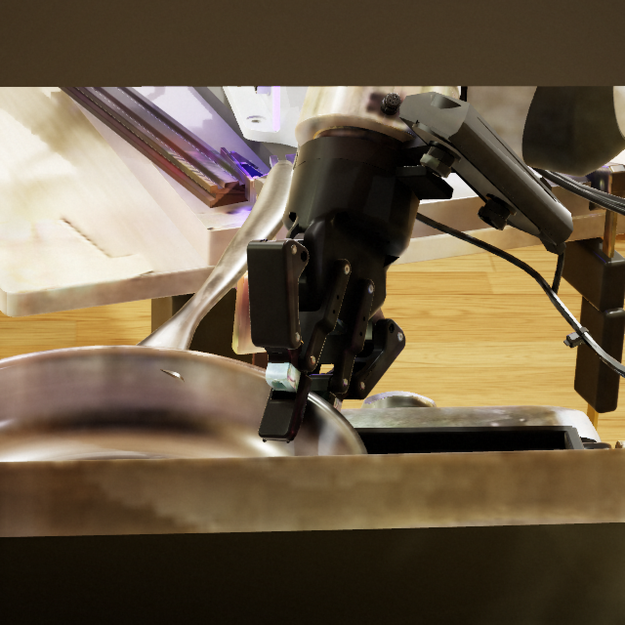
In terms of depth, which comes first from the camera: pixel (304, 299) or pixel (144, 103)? Pixel (304, 299).
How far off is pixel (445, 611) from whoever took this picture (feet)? 3 ft.
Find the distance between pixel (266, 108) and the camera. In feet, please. 7 ft.
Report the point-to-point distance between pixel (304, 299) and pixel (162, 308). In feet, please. 2 ft.
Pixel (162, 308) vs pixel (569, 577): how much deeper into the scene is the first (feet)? 4 ft.
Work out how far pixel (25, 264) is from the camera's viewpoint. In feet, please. 6 ft.
